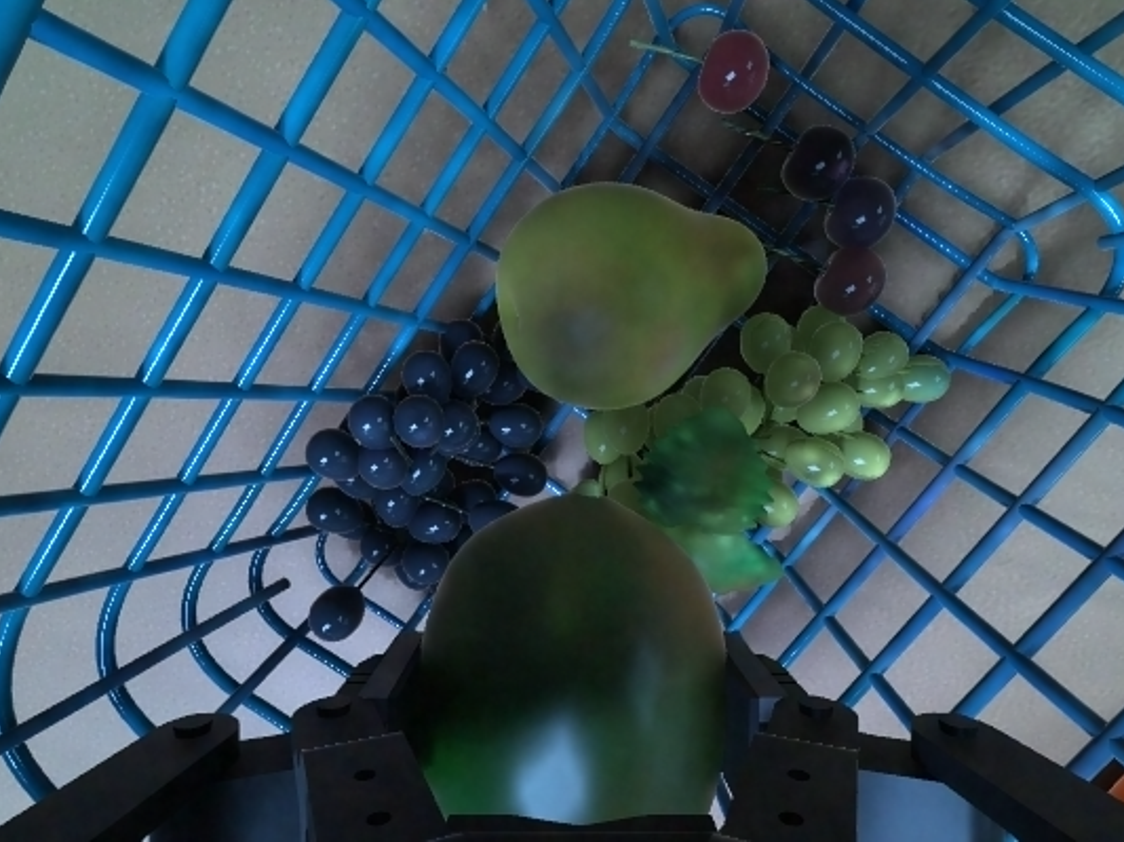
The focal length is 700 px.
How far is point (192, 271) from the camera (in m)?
0.14
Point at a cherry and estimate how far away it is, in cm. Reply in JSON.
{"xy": [855, 292], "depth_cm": 22.0}
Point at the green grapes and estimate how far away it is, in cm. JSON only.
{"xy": [730, 467], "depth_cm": 20.2}
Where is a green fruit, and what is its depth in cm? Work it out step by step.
Location: (629, 275)
Endpoints: (523, 375), (689, 208)
Size in the image = √((689 − 523)² + (375 − 208)²) = 235 px
Actual size ≈ 6.8 cm
Depth = focal length × actual size / size in the image = 700 × 6.8 / 235 = 20.3 cm
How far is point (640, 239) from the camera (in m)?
0.19
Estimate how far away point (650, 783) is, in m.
0.11
